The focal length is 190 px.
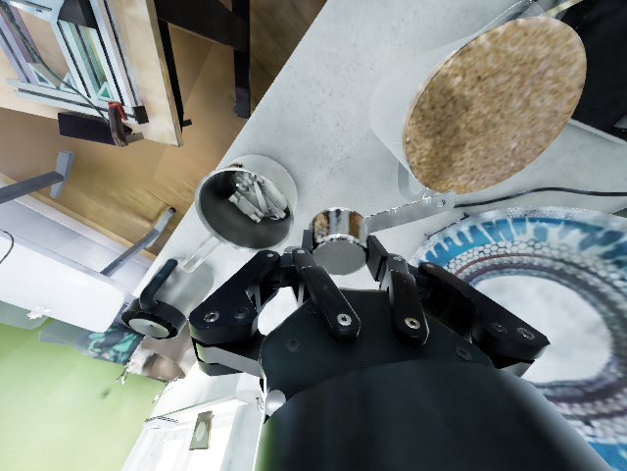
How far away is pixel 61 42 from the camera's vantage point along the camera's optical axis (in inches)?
15.82

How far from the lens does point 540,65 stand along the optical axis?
12.4 cm

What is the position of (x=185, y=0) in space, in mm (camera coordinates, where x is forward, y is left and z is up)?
(514, 338, 620)

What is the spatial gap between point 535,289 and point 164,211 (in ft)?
6.787

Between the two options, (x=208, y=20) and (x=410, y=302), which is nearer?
(x=410, y=302)

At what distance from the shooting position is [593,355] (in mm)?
291

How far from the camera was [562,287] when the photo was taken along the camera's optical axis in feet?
1.059

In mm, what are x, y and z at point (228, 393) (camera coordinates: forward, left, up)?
(1067, 465, -867)

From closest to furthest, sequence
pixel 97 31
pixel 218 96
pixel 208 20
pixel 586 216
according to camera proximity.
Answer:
pixel 586 216 → pixel 97 31 → pixel 208 20 → pixel 218 96

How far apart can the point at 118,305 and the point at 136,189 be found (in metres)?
0.875

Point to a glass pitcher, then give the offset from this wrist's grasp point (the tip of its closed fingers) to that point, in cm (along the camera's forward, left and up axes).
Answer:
[404, 95], offset (0.2, -5.9, 12.8)

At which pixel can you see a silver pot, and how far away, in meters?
(220, 218), 0.397 meters

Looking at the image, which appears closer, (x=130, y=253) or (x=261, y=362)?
(x=261, y=362)

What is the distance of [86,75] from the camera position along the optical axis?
43.3 cm

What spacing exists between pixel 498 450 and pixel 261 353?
0.188ft

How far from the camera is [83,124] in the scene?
49.9cm

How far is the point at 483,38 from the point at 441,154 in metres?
0.068

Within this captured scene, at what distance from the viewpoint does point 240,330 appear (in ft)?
0.227

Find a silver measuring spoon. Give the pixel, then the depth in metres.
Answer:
(331,228), 0.142 metres

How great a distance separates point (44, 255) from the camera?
89.0cm
